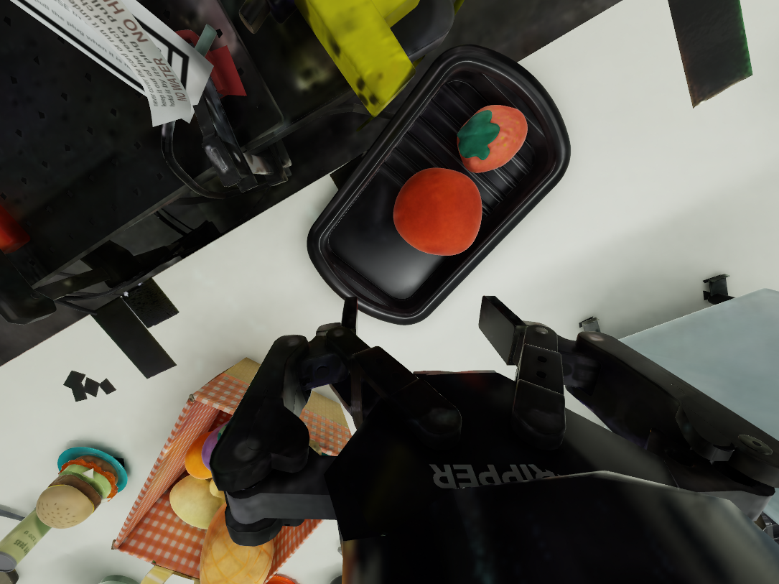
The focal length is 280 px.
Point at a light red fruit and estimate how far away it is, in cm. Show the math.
Location: (488, 126)
Edges: (471, 117), (511, 158)
Size in the image = √((511 − 471)² + (158 − 117)²) = 57 px
Physical size ≈ 4.9 cm
Depth = focal length × physical size / size in the image = 280 × 4.9 / 57 = 24.1 cm
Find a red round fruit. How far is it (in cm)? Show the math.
Location: (437, 202)
Edges: (393, 211), (481, 211)
Size in the image = 481 − 393 = 88 px
Physical size ≈ 7.5 cm
Depth = focal length × physical size / size in the image = 280 × 7.5 / 88 = 23.9 cm
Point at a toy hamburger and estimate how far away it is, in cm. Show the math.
Location: (53, 508)
Edges: (45, 489), (78, 523)
Size in the image = √((78 − 45)² + (523 − 489)²) = 47 px
Physical size ≈ 6.2 cm
Depth = focal length × physical size / size in the image = 280 × 6.2 / 47 = 36.9 cm
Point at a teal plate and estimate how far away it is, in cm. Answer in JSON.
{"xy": [81, 451], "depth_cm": 39.8}
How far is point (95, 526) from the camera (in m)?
0.466
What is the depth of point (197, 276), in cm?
32.3
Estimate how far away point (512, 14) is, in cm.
85.4
